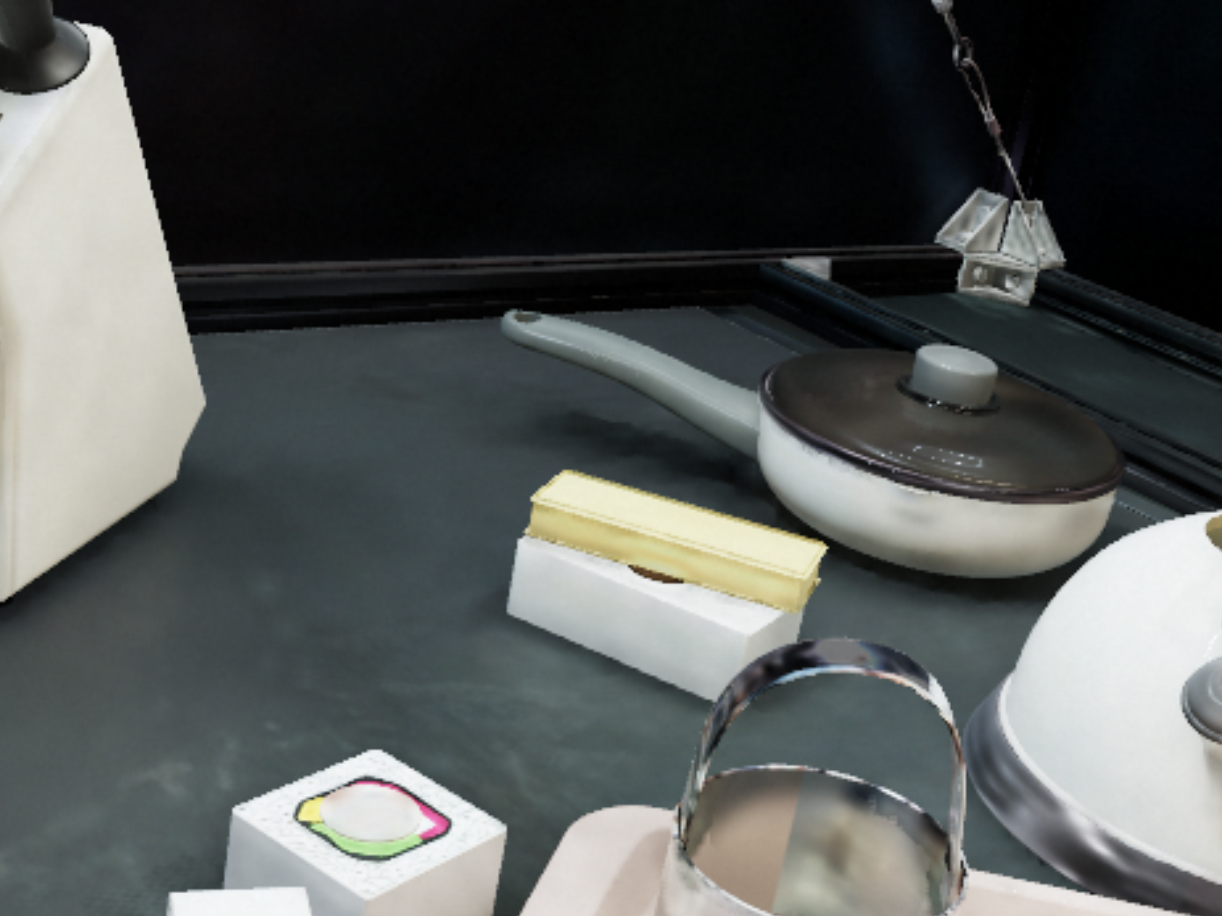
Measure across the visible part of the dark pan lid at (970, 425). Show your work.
Real size ≈ 11.9 cm
Opposite edges: (763, 374), (1126, 464)
Size in the image = √((1126 − 763)² + (464 − 374)²) = 374 px
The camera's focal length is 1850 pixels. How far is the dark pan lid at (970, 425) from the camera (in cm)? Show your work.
Depth = focal length × real size ÷ size in the image = 1850 × 11.9 ÷ 374 = 58.9 cm
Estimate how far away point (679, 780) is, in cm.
42.7
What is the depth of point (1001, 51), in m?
0.922
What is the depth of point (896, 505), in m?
0.547
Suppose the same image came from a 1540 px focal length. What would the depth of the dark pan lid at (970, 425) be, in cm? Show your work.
Depth = focal length × real size ÷ size in the image = 1540 × 11.9 ÷ 374 = 49.0 cm
